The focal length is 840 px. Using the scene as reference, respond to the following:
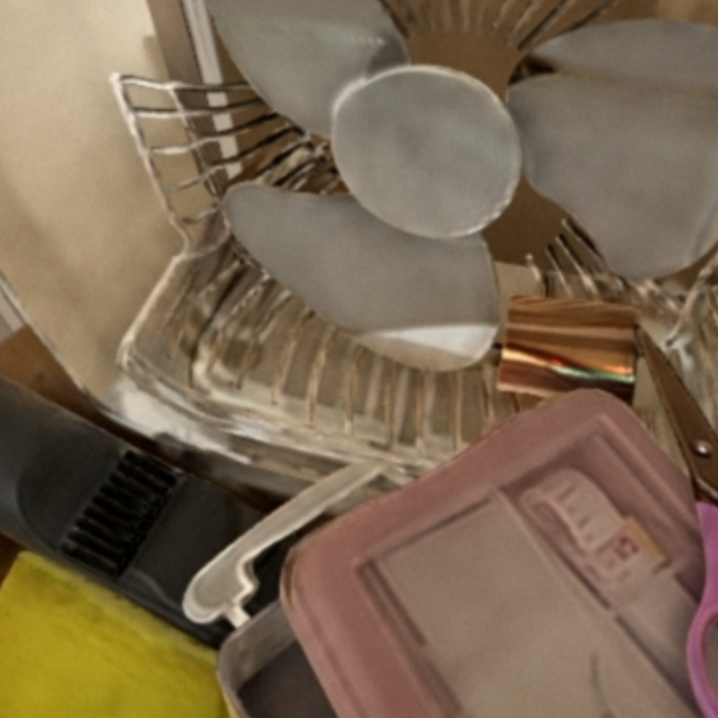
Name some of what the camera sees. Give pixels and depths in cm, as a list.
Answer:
- grey vacuum nozzle (72, 522): 24.9 cm
- pink handled scissors (699, 451): 20.0 cm

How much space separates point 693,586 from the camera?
7.31 inches

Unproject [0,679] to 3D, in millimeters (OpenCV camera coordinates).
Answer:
(-93, 80, 241)

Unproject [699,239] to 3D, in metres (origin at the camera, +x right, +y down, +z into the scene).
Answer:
(0.083, -0.030, 0.200)

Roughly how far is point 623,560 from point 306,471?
0.108 m

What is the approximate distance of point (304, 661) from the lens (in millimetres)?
215

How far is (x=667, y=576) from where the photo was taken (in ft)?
0.611

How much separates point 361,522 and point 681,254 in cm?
10.1

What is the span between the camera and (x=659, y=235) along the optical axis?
202 mm

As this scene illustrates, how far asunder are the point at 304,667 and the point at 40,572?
86mm

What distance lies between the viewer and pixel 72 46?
0.213 m

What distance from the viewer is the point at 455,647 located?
6.80 inches

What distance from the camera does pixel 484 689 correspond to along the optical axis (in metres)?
0.169

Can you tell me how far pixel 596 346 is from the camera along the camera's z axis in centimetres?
22.6

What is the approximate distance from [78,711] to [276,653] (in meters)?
0.057
